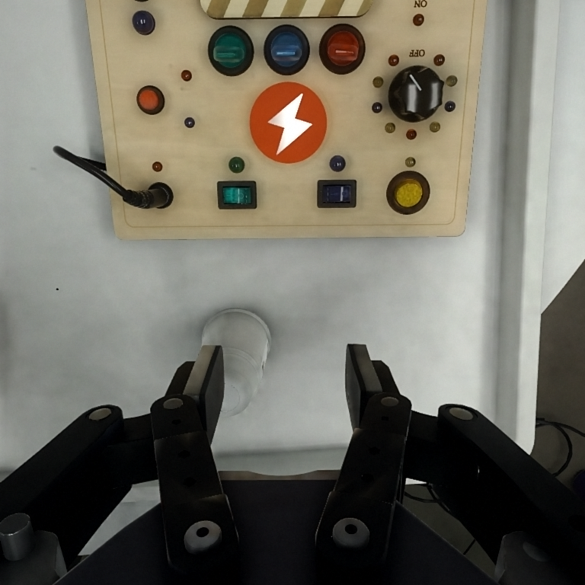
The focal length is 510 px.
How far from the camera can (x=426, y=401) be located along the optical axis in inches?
13.72

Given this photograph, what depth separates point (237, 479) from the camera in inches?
4.49

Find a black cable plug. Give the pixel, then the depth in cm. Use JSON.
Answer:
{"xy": [151, 200], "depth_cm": 25.4}

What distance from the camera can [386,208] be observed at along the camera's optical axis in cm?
27.6

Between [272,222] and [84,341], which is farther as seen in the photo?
[84,341]

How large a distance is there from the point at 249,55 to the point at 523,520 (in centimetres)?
22.9

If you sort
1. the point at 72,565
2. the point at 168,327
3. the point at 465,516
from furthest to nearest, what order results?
1. the point at 72,565
2. the point at 168,327
3. the point at 465,516

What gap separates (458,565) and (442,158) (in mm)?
218

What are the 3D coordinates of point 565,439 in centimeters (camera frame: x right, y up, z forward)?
(65.2, -35.2, 121.6)

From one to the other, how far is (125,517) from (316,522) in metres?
0.340

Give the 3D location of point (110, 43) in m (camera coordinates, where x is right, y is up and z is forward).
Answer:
(-0.090, 0.123, 0.251)

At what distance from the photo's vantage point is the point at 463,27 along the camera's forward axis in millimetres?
248

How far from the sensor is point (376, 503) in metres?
0.095

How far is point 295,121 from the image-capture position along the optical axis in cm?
26.2

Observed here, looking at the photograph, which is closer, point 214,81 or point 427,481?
point 427,481

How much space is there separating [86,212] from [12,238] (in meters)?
0.050

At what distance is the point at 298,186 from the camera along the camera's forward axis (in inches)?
10.74

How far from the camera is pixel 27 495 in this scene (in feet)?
0.350
